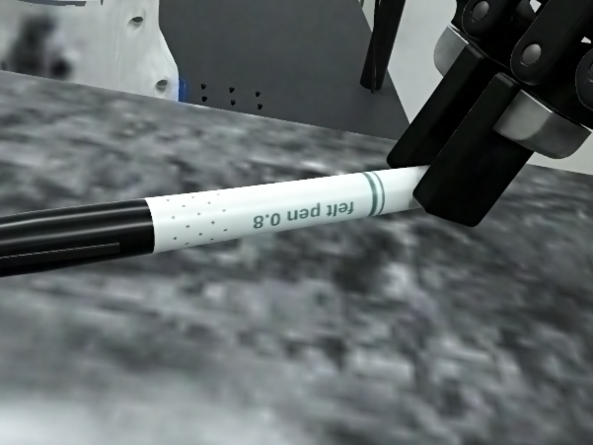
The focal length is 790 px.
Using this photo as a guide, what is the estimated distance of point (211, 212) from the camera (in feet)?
0.57

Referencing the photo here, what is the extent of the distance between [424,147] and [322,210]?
0.113 feet

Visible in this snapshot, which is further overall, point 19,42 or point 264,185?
point 19,42

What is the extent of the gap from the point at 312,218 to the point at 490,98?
0.05 metres

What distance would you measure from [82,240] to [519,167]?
0.349ft

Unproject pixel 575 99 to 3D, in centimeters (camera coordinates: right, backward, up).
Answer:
(6.0, -16.8, 2.7)

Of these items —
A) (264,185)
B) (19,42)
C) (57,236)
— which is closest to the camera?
(57,236)

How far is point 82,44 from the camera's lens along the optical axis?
39.4cm

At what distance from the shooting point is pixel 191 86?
2.028ft

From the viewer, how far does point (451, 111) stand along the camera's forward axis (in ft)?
0.64

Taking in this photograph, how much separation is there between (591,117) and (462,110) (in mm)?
32

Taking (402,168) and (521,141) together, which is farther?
(402,168)

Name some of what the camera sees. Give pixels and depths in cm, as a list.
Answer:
- marker (227,223): 17.5 cm

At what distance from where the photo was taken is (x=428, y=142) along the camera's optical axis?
0.651ft

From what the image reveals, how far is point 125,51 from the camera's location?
16.29 inches

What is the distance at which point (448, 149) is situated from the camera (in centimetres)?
18.8

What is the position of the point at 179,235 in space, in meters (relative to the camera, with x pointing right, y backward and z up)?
(-0.025, -0.170, -0.003)

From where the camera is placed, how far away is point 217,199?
175 millimetres
